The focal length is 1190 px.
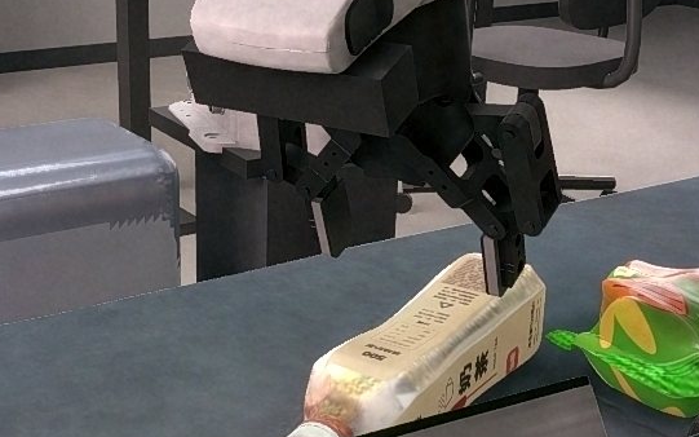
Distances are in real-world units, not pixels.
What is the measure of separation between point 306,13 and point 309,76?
0.028 metres

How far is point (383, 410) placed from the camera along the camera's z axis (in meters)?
0.548

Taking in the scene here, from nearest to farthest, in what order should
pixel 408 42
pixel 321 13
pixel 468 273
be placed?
pixel 321 13 → pixel 408 42 → pixel 468 273

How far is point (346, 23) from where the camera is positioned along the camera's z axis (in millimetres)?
425

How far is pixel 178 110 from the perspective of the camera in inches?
45.71

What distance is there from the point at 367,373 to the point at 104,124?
569 millimetres

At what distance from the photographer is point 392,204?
111.1 centimetres

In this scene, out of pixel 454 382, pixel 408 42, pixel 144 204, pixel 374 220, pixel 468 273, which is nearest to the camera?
pixel 408 42

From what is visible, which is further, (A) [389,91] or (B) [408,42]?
(B) [408,42]

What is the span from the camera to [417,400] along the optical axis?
1.823 ft

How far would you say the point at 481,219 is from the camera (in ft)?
1.762

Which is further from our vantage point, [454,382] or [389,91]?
[454,382]

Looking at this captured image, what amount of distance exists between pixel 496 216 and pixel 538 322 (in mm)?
169

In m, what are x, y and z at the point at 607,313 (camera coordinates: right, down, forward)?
(0.143, 0.052, 0.656)

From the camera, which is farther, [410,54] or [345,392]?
[345,392]

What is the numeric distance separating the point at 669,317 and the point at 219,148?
0.514 metres

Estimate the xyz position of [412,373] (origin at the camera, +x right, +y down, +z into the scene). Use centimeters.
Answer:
(3.0, 7.3, 56.0)

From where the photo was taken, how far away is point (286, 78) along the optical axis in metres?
0.450

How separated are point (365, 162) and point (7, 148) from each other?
1.683 feet

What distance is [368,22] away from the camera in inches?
17.26

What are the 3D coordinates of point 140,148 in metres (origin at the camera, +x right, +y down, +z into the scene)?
(-0.175, -0.059, 0.993)

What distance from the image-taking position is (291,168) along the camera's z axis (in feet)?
1.928

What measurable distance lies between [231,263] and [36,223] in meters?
0.228
